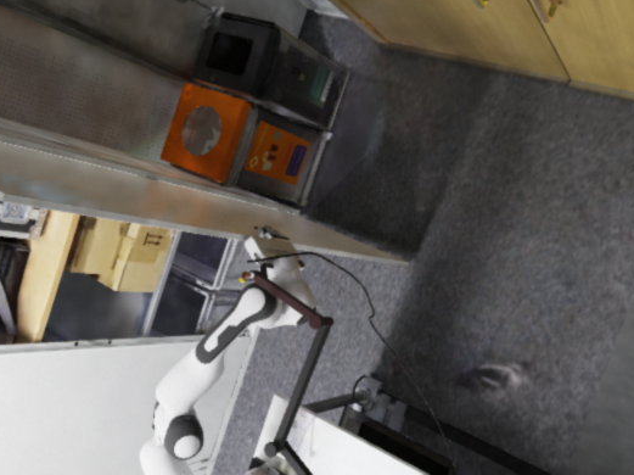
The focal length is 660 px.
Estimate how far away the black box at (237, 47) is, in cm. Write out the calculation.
Real size: about 27.1 cm
Endpoints: (224, 89), (245, 23)
Size in the image = sqrt((245 - 224)^2 + (89 - 23)^2) = 69 px
Distance = focal length * real size / size in the image = 660 * 27.1 / 69 = 259.2 cm
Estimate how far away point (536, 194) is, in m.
2.659
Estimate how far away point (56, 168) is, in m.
1.701
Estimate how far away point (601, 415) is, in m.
2.461
